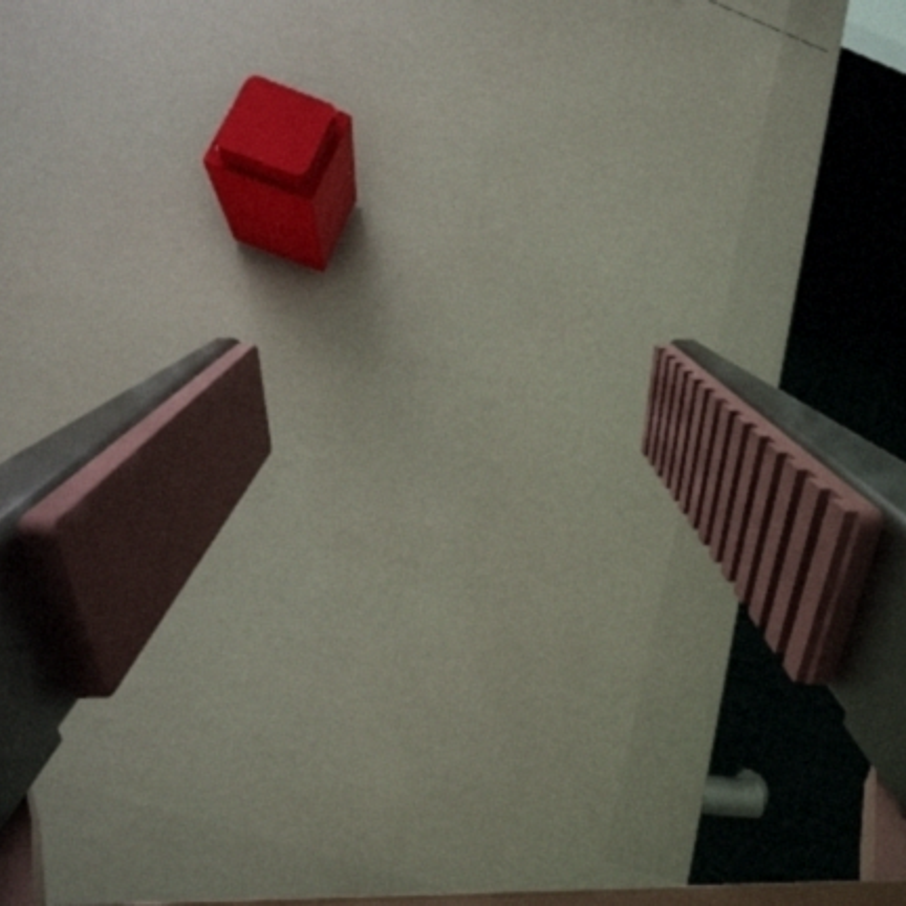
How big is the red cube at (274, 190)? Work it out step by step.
Real size ≈ 5.2 cm
Edges: (253, 247), (311, 96)
Apparent size = √((311 - 253)² + (247 - 96)²) = 162 px
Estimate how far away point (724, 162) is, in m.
0.251
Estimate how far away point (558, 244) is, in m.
0.230
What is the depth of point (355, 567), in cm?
19.1
